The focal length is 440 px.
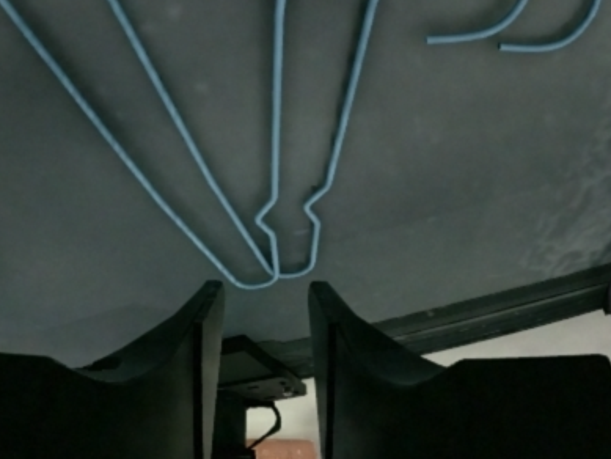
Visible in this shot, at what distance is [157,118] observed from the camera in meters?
0.21

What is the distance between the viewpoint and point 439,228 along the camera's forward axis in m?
0.29

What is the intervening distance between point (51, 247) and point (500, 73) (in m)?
0.31

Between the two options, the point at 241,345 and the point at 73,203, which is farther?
the point at 241,345

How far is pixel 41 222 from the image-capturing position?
26.6cm

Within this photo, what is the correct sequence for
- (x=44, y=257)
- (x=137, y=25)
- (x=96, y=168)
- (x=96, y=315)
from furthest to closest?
(x=96, y=315), (x=44, y=257), (x=96, y=168), (x=137, y=25)

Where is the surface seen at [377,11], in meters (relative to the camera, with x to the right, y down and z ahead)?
(0.032, -0.097, 0.178)

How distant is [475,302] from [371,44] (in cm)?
26.6

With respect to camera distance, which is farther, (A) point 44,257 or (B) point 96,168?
(A) point 44,257

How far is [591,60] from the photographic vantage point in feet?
0.62

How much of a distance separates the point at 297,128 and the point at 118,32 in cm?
10.2

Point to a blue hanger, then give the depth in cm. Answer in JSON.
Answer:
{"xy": [360, 52], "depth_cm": 18.8}

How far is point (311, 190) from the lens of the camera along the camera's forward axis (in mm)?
263

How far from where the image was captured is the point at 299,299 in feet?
1.17

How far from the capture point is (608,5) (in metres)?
0.16

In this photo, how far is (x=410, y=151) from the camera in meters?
0.24

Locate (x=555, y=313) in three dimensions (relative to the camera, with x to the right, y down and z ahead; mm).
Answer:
(265, 81, 407)

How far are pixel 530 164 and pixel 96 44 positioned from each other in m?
0.25
